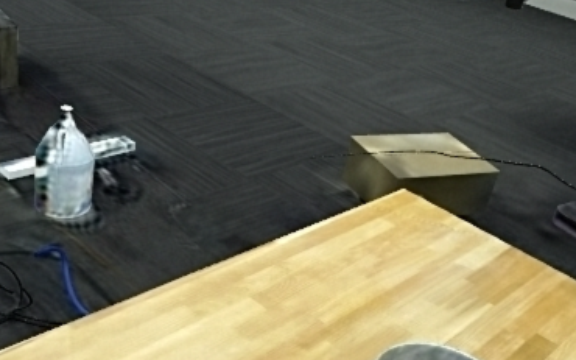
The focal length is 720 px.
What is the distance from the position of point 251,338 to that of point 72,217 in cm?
162.2

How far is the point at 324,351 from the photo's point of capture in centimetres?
68.4

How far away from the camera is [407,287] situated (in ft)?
2.652

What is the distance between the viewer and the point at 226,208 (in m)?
2.410

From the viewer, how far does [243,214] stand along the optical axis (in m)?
2.393

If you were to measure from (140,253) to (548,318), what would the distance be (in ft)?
4.836

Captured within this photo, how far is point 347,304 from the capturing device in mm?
759

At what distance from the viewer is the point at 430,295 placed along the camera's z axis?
2.633 feet

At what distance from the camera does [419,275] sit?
0.837 metres

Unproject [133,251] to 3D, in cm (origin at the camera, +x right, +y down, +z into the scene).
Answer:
(-44.8, 20.8, 208.7)

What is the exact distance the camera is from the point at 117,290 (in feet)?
6.273

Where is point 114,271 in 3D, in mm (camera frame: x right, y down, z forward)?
(-478, 254, 1984)

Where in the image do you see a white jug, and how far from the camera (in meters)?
(70, 186), 2.129 meters
